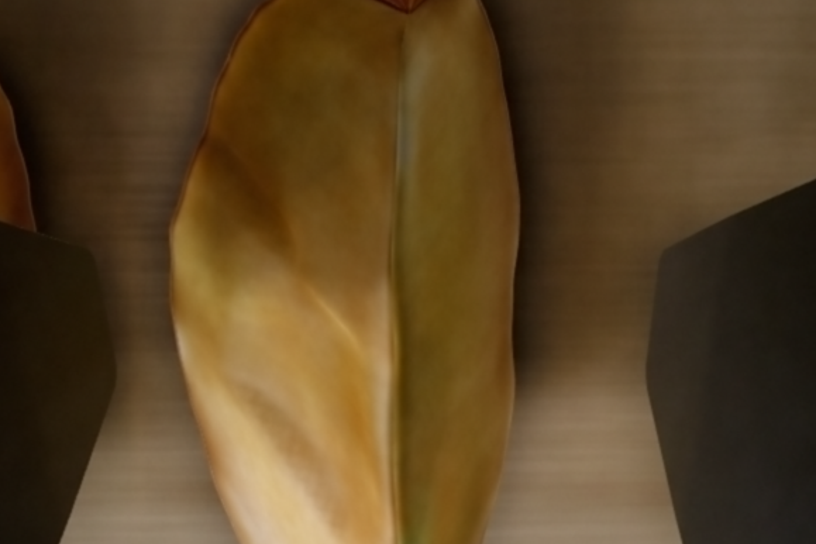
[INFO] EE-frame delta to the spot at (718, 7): Right 24 mm / up 17 mm / forward 13 mm.
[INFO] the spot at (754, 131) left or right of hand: Right.
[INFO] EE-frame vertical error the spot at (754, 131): Up 7 mm.
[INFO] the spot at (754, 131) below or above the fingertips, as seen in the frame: Above.
